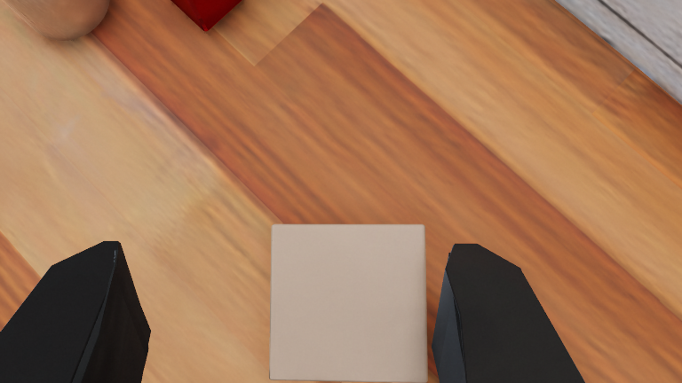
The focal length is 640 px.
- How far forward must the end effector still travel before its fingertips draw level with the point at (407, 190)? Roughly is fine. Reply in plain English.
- Around 7 centimeters to go.
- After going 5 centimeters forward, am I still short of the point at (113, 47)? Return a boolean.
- True
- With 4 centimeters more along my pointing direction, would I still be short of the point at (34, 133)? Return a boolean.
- True
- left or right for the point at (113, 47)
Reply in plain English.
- Left!
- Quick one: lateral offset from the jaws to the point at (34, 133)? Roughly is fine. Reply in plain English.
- Just about 9 centimeters to the left.
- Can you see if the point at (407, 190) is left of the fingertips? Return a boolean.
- False
